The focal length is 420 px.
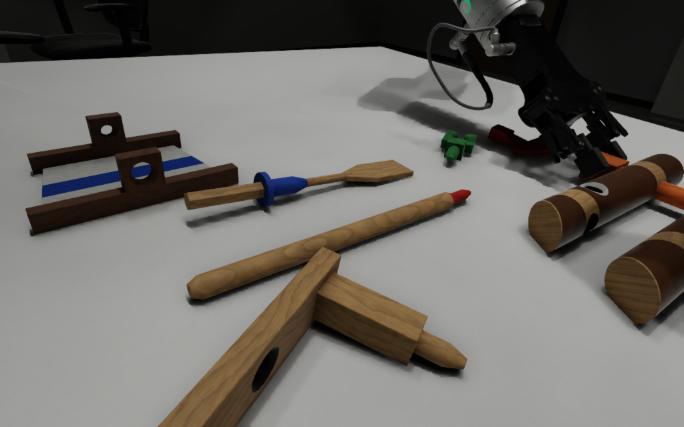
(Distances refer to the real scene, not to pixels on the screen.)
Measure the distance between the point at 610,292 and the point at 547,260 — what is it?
0.04 meters

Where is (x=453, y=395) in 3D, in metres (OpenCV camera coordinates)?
(0.043, 0.071, 0.163)

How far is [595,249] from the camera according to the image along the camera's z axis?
0.852 feet

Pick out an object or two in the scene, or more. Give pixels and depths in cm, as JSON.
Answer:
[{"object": "green forked peg", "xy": [467, 143], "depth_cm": 37.4}, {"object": "oar", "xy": [383, 169], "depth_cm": 32.7}, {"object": "log", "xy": [548, 227], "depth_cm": 25.0}, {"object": "mast", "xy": [369, 226], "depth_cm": 24.5}, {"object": "sail", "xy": [115, 164], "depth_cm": 31.0}, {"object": "wooden bracket", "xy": [369, 317], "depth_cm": 17.0}]

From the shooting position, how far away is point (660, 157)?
32.8 centimetres

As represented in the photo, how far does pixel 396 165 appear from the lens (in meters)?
0.34

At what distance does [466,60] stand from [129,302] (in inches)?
14.35

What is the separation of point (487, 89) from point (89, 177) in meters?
0.34

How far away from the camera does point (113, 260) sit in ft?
0.72

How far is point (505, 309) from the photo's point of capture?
208 millimetres

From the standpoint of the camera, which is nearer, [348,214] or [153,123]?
[348,214]

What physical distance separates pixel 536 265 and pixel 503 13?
0.736 ft

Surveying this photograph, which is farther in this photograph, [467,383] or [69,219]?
[69,219]

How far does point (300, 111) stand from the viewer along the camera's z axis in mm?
464

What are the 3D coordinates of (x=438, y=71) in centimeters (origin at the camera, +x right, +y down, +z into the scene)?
(16.2, -23.9, 70.3)

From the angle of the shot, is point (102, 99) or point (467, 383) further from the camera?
point (102, 99)

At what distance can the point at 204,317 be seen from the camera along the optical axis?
0.624 ft

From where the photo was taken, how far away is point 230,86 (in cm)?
53.4
